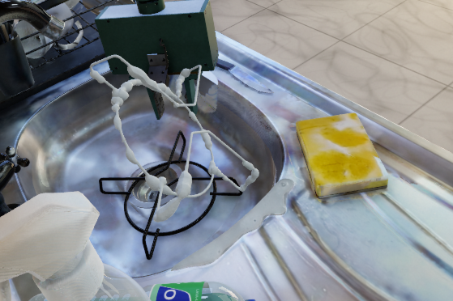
- Compared to 100 mm, is the yellow sponge wider? Write 1 for yes and 0 for no.
- 0
- Okay, the black dish drying rack at [10, 80] versus the yellow sponge: which one's closer to the camera?
- Looks like the yellow sponge.
- How much distance separates the camera from the black wire stove rack at [151, 233] in mm?
- Around 611 mm.
